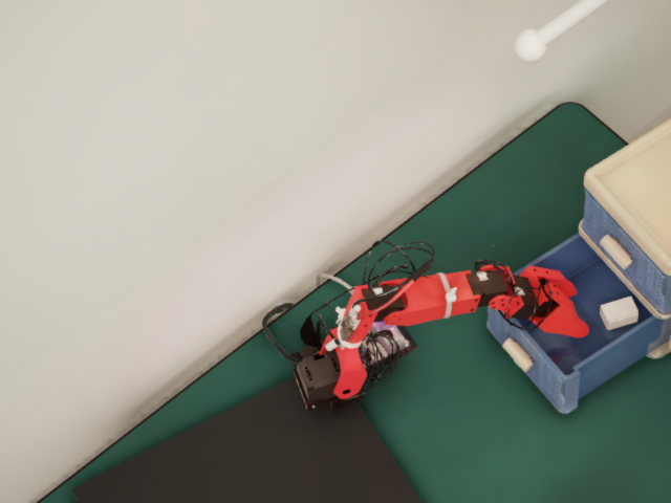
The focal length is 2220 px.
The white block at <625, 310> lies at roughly 2.09 m from the camera.
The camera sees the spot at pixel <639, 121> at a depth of 2.46 m.
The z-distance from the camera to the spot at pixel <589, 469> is 2.03 m.
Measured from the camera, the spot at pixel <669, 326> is 2.07 m away.
